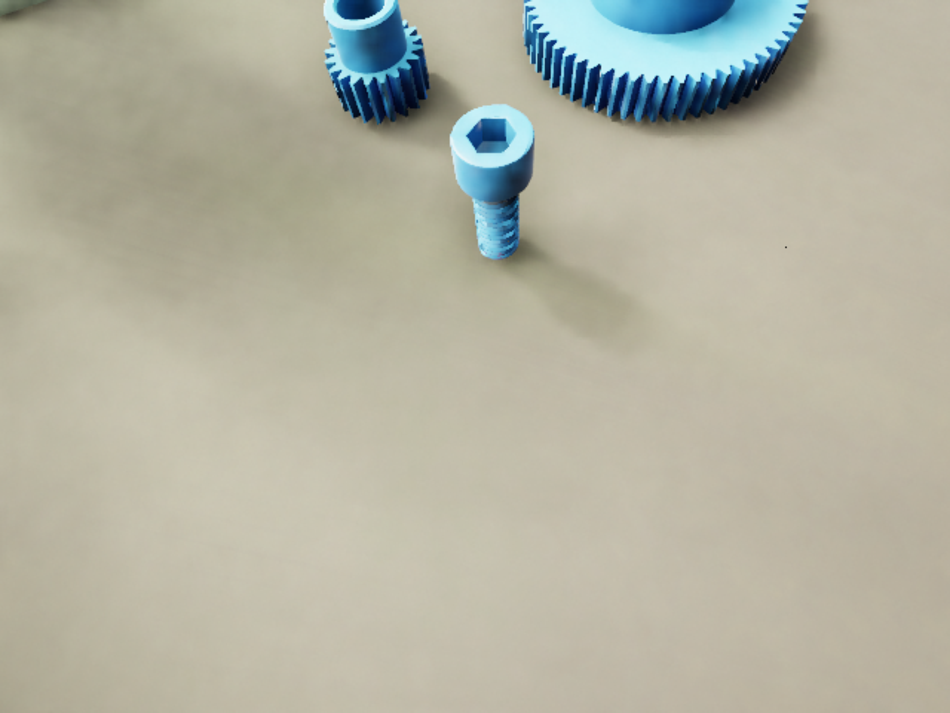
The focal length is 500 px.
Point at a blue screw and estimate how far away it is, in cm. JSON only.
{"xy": [483, 143], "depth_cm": 8.2}
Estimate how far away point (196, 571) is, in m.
0.083
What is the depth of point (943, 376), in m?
0.085
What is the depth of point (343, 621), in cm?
7.8
